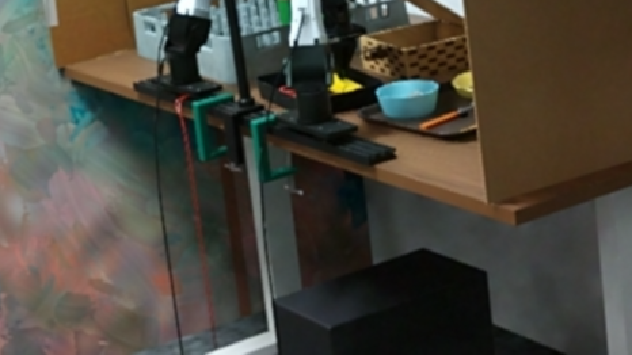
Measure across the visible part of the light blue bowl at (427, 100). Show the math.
True size ≈ 10.7 cm
Edge pixels: (380, 102), (436, 97)
Size in the image = √((436 - 380)² + (102 - 97)²) = 56 px
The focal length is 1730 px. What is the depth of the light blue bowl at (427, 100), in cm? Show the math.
Depth = focal length × true size / size in the image = 1730 × 10.7 / 56 = 330.6 cm
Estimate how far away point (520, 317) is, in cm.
411.3
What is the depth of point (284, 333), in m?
3.547
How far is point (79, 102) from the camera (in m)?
4.163
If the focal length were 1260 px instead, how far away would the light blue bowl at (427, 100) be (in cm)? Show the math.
Depth = focal length × true size / size in the image = 1260 × 10.7 / 56 = 240.8 cm
